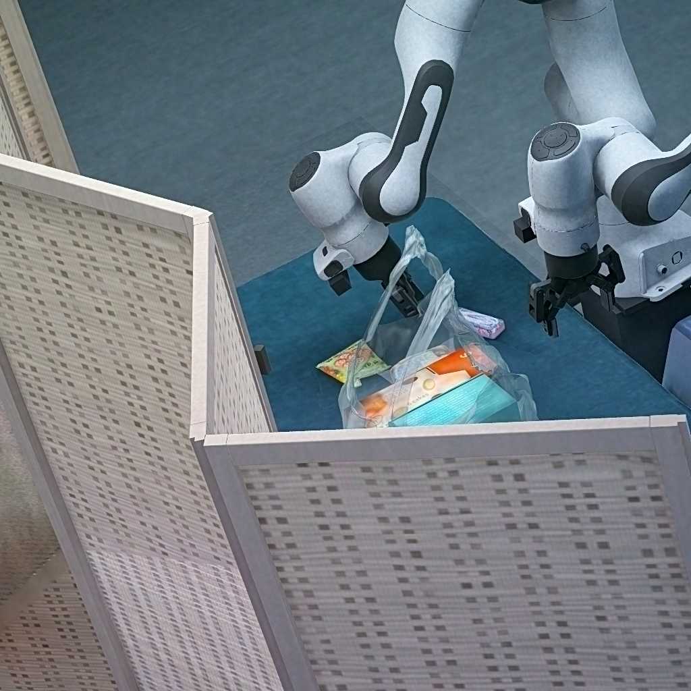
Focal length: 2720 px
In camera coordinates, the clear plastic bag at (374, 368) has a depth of 4.21 meters.
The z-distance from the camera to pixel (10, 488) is 4.55 meters.
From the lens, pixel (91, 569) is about 3.85 meters away.
